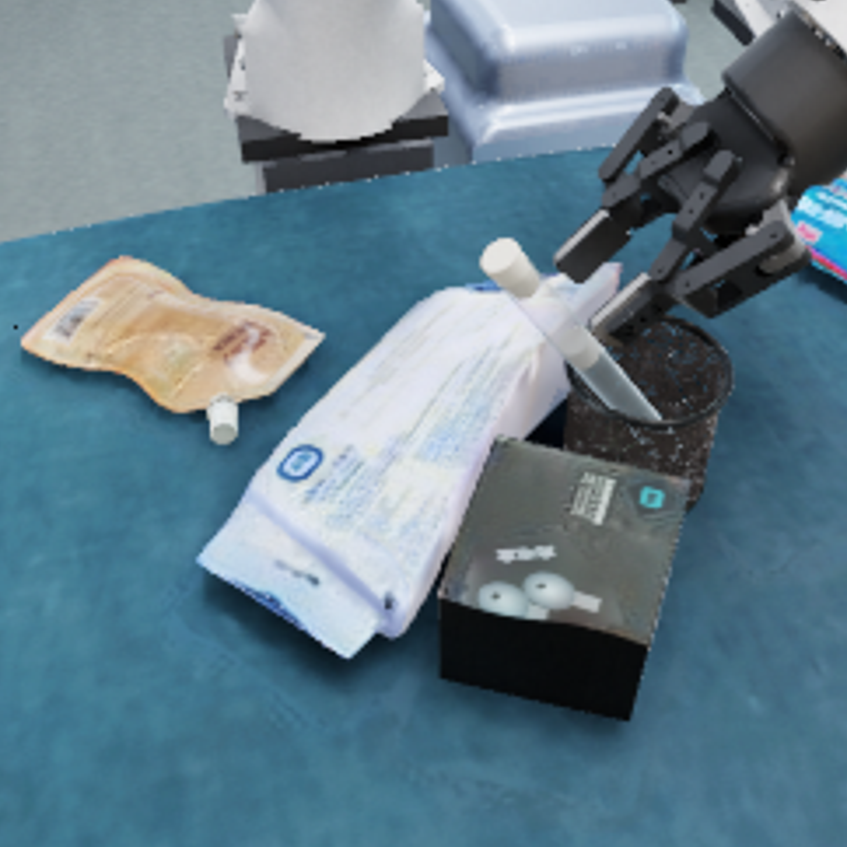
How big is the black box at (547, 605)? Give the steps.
True span ≈ 12.5 cm
Edges: (524, 699), (585, 455)
Span in pixels = √((585 − 524)² + (699 − 455)²) = 252 px
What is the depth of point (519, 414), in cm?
60.6
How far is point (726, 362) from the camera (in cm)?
61.1
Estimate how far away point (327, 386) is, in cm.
69.7
